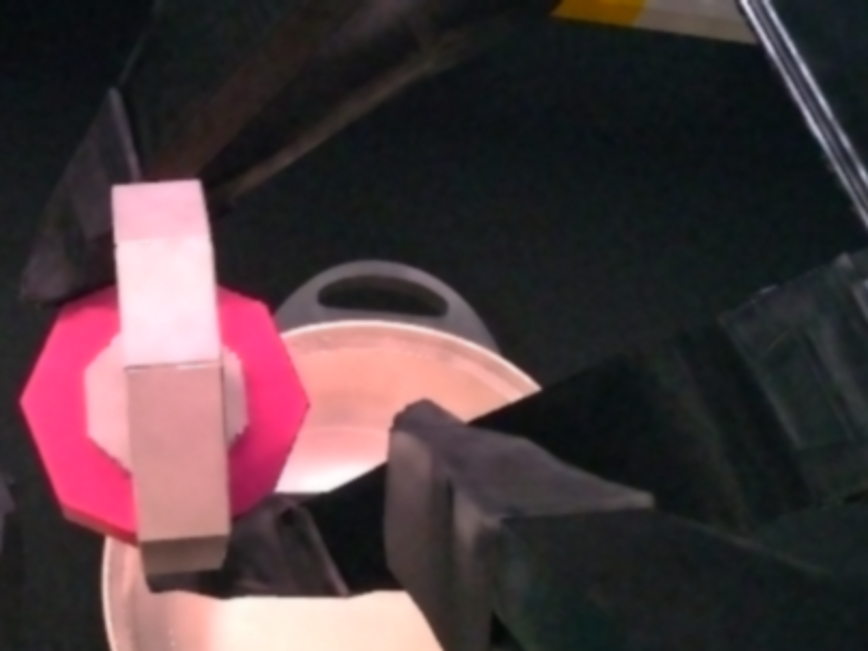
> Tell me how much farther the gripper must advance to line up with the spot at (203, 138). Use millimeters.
The spot at (203, 138): 48 mm.
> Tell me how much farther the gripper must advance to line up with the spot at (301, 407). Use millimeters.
The spot at (301, 407): 43 mm.
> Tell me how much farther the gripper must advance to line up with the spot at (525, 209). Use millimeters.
The spot at (525, 209): 253 mm.
